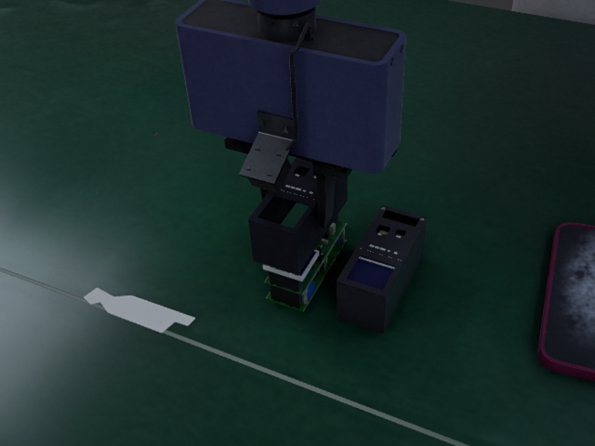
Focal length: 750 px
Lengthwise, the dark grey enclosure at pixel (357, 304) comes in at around 4.1 inches.
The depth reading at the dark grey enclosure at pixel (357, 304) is 22.6 inches.
